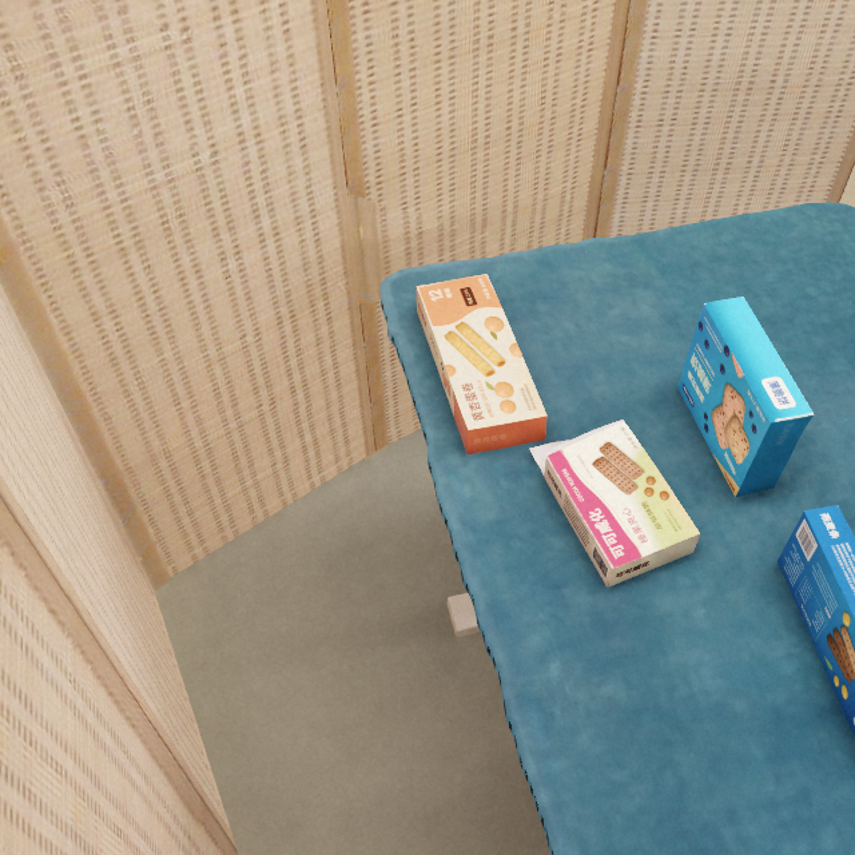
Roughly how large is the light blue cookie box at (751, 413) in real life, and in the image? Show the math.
Actual span ≈ 19.1 cm
Endpoints: (700, 315), (782, 471)
Apparent span = √((782 − 700)² + (471 − 315)²) = 176 px
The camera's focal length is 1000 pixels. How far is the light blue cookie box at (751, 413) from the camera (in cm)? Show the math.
Distance from the camera = focal length × actual span / apparent span = 1000 × 19.1 / 176 = 108.5 cm
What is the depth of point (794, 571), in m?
1.014
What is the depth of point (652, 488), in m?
1.048
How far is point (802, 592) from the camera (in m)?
1.003
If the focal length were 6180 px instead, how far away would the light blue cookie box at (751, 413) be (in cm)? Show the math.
Distance from the camera = focal length × actual span / apparent span = 6180 × 19.1 / 176 = 670.7 cm
